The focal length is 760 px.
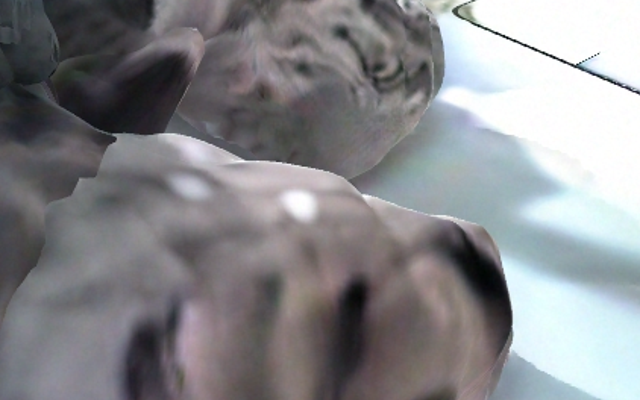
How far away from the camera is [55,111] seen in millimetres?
131

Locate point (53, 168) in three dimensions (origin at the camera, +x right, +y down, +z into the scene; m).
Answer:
(-0.043, -0.005, 0.122)

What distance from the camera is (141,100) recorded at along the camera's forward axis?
0.183m

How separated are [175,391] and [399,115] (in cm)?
12.8

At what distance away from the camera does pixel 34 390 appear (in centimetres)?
9.8

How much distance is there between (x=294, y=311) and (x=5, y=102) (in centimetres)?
6.1

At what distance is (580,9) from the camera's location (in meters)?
0.308

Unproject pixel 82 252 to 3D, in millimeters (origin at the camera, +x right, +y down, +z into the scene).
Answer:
(-34, 8, 109)

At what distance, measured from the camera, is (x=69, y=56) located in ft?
0.622

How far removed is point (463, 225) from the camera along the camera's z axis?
0.142 meters

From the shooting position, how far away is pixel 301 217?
0.126 m

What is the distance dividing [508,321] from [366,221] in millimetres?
32

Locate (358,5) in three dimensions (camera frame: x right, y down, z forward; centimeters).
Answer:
(1.0, -5.2, 20.2)

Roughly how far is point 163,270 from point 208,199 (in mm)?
19

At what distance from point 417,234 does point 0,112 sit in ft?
0.243

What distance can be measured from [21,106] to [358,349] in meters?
0.070

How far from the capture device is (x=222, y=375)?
104mm

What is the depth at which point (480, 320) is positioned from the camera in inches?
5.28
